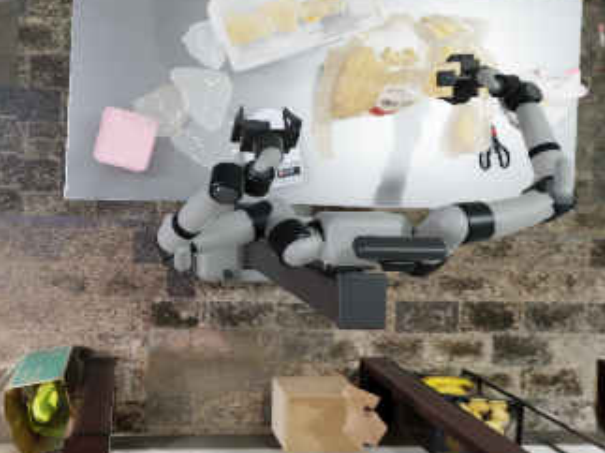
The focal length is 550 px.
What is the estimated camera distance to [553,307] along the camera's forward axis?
296.5 cm

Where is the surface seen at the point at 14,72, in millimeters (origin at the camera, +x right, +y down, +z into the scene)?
(-1242, -667, 2101)

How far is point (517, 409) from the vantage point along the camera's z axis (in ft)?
8.269

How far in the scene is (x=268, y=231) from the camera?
1.293 m

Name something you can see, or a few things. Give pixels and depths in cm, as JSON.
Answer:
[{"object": "clear plastic bag", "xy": [203, 87], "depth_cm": 149.1}]

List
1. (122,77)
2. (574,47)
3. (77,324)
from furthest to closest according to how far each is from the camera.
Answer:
(77,324), (574,47), (122,77)

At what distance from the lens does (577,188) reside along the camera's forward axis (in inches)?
116.47

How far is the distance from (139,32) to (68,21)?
0.947m

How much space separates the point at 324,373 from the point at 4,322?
4.772 feet

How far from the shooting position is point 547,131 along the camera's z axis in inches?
56.95

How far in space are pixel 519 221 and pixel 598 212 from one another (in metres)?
1.906

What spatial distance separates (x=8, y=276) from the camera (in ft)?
7.081

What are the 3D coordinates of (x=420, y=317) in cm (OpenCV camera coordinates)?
(47.8, 40.5, 276.6)

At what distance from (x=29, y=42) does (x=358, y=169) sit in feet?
4.961

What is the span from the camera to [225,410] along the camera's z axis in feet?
8.238

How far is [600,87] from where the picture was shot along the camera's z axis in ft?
9.696

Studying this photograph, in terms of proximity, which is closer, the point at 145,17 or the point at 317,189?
the point at 145,17

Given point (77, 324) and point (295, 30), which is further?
point (77, 324)
